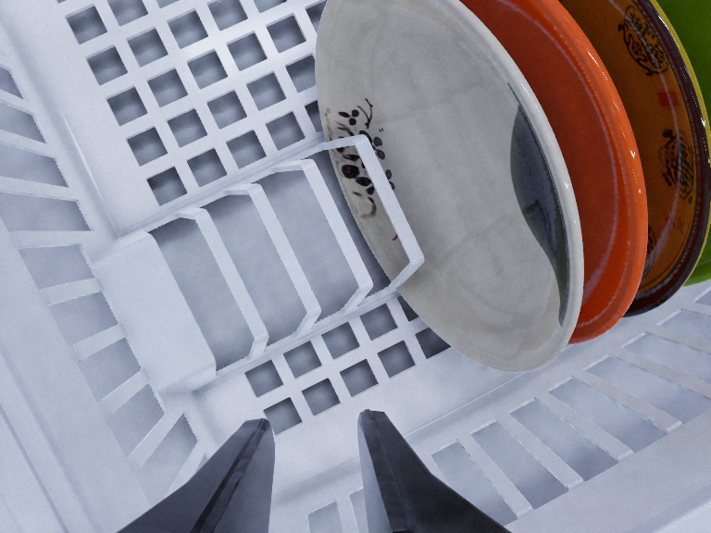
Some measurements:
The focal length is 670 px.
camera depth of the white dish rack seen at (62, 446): 18.3 cm
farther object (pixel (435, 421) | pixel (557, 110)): pixel (435, 421)
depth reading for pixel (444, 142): 24.7 cm
